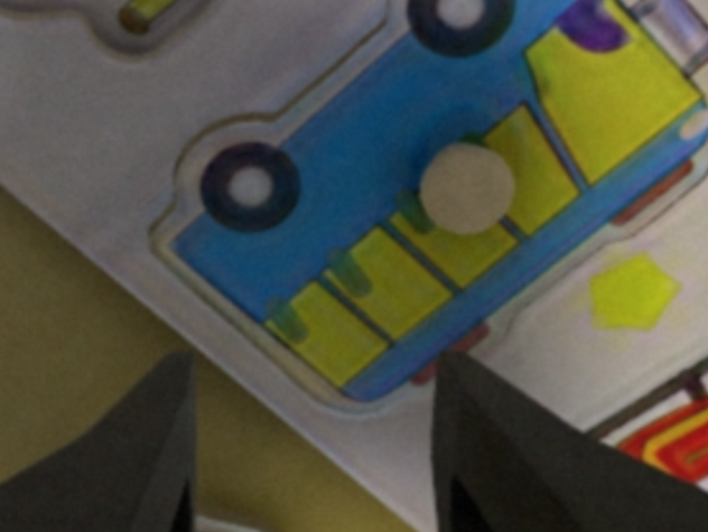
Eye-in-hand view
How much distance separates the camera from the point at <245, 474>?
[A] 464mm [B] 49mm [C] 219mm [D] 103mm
C
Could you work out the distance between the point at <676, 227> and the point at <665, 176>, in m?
0.008m
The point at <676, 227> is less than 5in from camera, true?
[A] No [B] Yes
A
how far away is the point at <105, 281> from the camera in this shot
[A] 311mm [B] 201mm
B
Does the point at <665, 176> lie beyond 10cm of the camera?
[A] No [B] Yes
B
